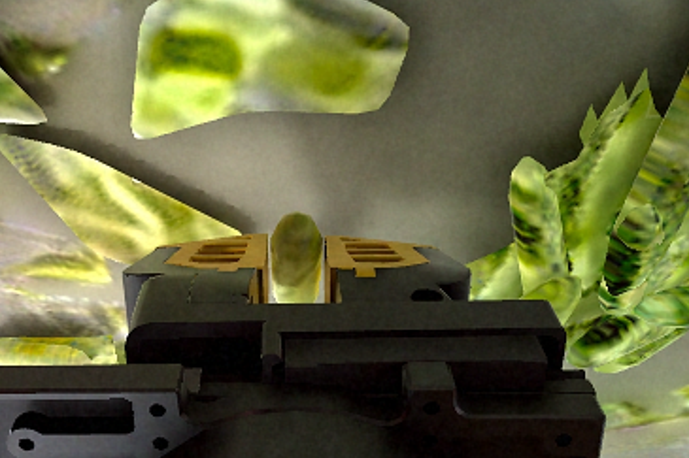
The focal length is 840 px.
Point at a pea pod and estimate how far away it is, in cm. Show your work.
Position in the image: (289, 242)
Edge pixels: (270, 257), (322, 257)
Size in pixels = 322 - 270 = 52 px
Physical size ≈ 1.3 cm
Depth = focal length * physical size / size in pixels = 840 * 1.3 / 52 = 21.0 cm
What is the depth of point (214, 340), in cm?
13.9
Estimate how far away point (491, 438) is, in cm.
12.9
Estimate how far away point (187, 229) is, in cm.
24.1
